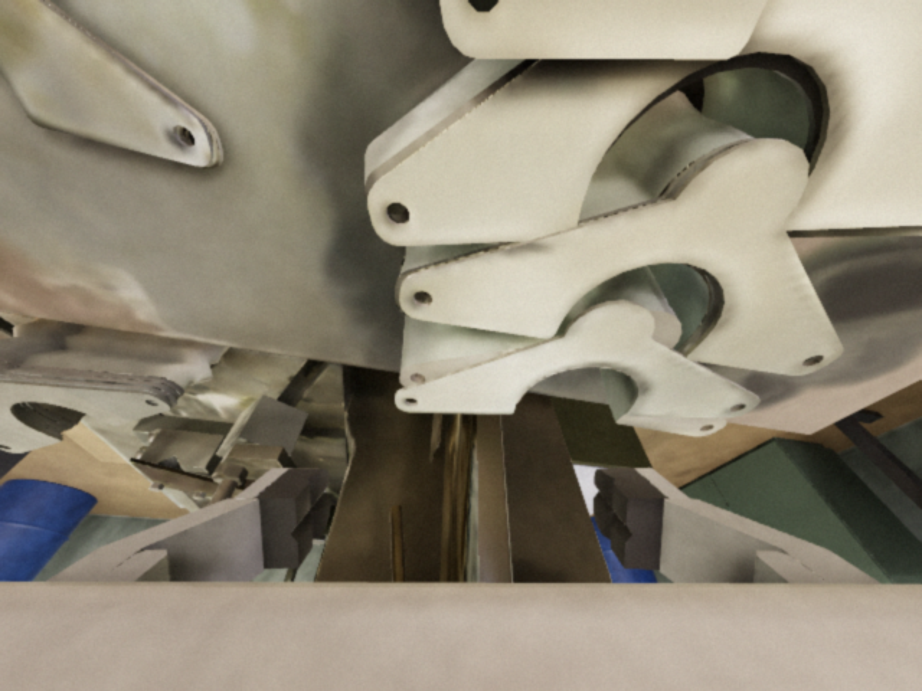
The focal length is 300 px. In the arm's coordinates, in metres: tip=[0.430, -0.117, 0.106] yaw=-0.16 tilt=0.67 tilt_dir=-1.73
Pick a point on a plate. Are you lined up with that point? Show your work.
Plate: at (630, 336)
Spot straight below the gripper: (461, 285)
Gap right in the picture ≈ 0.073 m
Gap up in the picture ≈ 0.006 m, after correcting for the viewing angle (in raw pixels, the point is below the landing spot)
Picture right, in the arm's axes = (cos(yaw), sin(yaw)) = (cos(-0.16), sin(-0.16)) = (0.987, -0.159)
Picture up, in the arm's axes = (-sin(yaw), cos(yaw)) = (0.159, 0.987)
Move = gap right × picture right + gap up × picture up = 0.073 × (0.987, -0.159) + 0.006 × (0.159, 0.987) = (0.073, -0.006) m
Goal = tip + move = (0.430, -0.117) + (0.073, -0.006) = (0.503, -0.123) m
Length of the move = √(0.073² + (-0.006)²) = 0.073 m
Lined up (within 0.02 m)? 0.073 ≥ 0.02, so no
